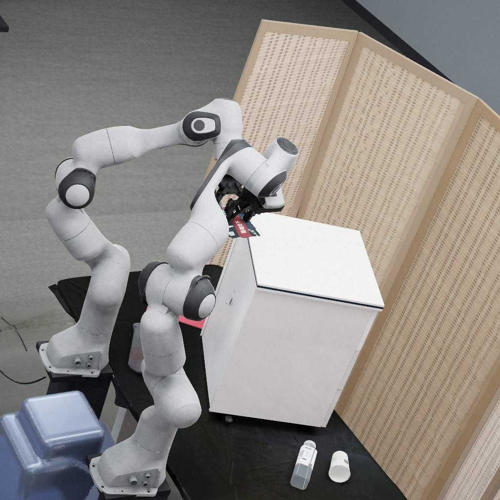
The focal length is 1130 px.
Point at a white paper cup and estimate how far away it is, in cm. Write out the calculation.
Position in the image: (339, 472)
Endpoints: (339, 451), (339, 482)
Size in pixels = 482 − 451 = 31 px
Real size ≈ 9.9 cm
Depth = focal length × real size / size in pixels = 1130 × 9.9 / 31 = 360.9 cm
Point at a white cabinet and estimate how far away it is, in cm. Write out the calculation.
Position in the image: (280, 304)
Endpoints: (258, 418), (325, 224)
Size in pixels = √((325 − 258)² + (418 − 224)²) = 205 px
Real size ≈ 65.4 cm
Depth = focal length × real size / size in pixels = 1130 × 65.4 / 205 = 360.5 cm
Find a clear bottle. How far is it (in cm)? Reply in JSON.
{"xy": [307, 449], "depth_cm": 351.0}
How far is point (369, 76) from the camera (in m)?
4.028
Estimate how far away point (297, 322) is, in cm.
336.5
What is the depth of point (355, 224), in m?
4.258
